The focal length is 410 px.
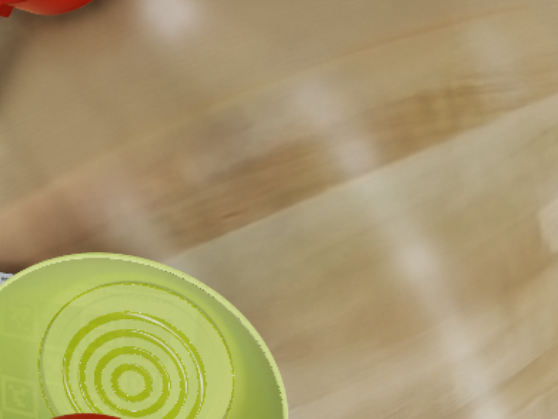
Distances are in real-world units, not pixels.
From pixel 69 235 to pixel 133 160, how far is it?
44 mm

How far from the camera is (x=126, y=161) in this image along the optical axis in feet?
0.54

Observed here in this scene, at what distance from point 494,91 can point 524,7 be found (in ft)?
0.23

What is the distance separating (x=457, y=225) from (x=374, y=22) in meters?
0.10

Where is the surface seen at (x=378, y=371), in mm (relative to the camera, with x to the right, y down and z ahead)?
(50, 74, 180)

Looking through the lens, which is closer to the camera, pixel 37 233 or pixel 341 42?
pixel 37 233

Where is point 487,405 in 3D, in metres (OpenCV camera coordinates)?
(0.122, 0.102, 0.191)

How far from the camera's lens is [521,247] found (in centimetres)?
19.4

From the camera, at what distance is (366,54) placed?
0.596 ft

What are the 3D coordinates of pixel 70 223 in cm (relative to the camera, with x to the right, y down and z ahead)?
(-8.9, 0.5, 15.9)

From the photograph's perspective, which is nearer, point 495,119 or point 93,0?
point 93,0

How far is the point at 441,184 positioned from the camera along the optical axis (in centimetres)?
18.6

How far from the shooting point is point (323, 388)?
17.6 centimetres

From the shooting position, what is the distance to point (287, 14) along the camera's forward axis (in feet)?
0.58

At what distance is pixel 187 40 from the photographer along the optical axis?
16.9cm

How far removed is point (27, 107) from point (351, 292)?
0.554ft

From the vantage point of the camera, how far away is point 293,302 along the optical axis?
0.571 ft

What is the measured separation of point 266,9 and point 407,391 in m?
0.19

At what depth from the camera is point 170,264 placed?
166 mm

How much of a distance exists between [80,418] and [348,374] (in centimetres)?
13.2

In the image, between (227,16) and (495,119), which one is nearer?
(227,16)
